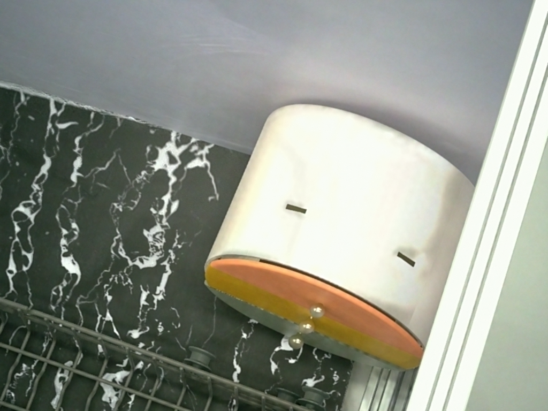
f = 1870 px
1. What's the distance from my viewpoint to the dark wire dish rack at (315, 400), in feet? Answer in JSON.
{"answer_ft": 6.1}
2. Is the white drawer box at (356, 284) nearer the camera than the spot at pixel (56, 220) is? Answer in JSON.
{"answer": true}
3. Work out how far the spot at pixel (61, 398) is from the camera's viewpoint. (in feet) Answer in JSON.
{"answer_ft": 6.4}
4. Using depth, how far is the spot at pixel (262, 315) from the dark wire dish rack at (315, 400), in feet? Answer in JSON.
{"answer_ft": 0.4}
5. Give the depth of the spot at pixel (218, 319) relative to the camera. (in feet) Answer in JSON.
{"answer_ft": 6.5}
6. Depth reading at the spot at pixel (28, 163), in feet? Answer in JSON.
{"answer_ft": 6.7}
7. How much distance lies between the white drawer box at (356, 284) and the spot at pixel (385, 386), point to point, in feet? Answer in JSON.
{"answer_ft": 0.9}
